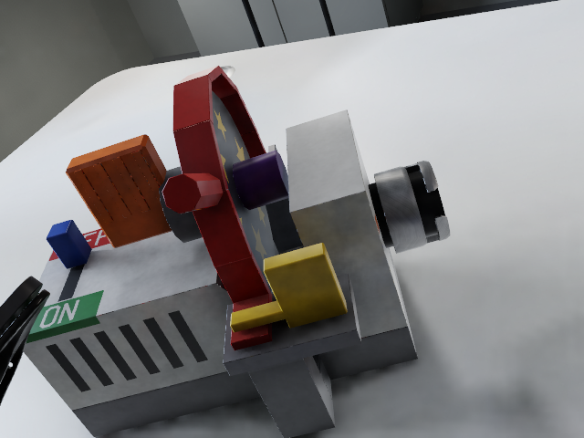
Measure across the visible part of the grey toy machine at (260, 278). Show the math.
Physical span: about 22.8 cm
Edges: (55, 224), (407, 318)
Apparent span = sqrt((407 - 55)^2 + (318 - 224)^2) = 364 px
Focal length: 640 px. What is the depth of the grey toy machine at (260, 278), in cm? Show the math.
Depth = focal length * physical span / apparent span = 640 * 22.8 / 364 = 40.1 cm
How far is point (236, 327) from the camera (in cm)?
31.4
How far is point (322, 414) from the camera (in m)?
0.37
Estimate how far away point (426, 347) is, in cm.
40.6
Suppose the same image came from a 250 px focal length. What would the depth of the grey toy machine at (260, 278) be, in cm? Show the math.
Depth = focal length * physical span / apparent span = 250 * 22.8 / 364 = 15.7 cm
